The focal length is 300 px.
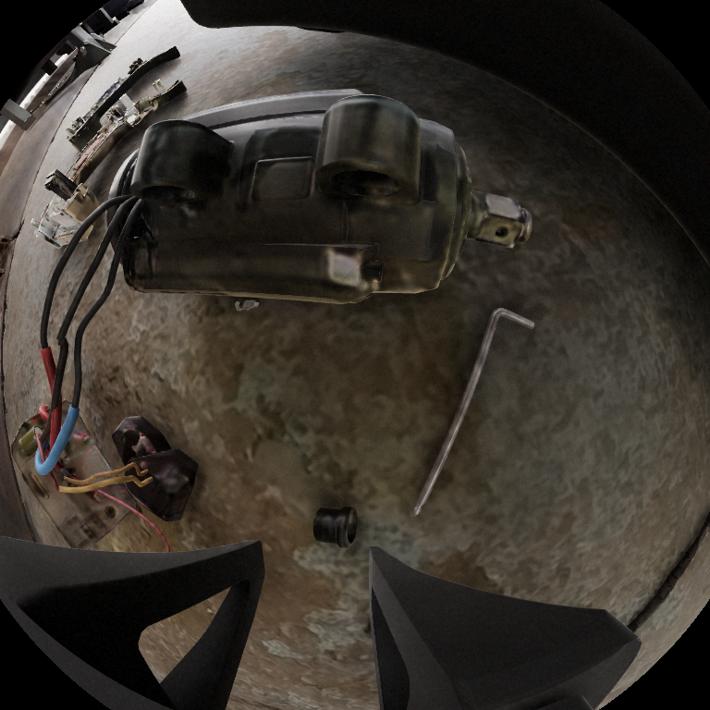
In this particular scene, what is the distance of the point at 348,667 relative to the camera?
0.097 m

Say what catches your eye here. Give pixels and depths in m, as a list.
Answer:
- silver hex key (438, 468): 0.101 m
- black round cap (324, 525): 0.093 m

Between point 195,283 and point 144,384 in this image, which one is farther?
point 144,384

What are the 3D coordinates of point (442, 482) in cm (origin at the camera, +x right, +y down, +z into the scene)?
(3.4, 4.9, 10.4)

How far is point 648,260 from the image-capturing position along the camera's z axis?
9.8 cm

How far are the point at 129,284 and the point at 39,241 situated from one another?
28.1 cm

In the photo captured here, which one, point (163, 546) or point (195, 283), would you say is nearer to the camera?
point (195, 283)

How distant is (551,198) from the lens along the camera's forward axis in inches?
4.25

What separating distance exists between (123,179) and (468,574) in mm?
198

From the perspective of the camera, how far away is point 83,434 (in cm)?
9.0

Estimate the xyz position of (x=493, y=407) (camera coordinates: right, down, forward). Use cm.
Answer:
(5.3, 2.0, 10.4)

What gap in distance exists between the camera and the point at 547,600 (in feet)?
0.291

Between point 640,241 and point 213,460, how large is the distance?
0.243 meters

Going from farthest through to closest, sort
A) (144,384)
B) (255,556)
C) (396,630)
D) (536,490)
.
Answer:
(144,384)
(536,490)
(255,556)
(396,630)

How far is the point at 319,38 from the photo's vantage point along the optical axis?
141mm

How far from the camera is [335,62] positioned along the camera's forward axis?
0.439 feet

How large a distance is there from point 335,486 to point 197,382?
7.5 cm

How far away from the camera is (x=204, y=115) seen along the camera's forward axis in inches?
2.52
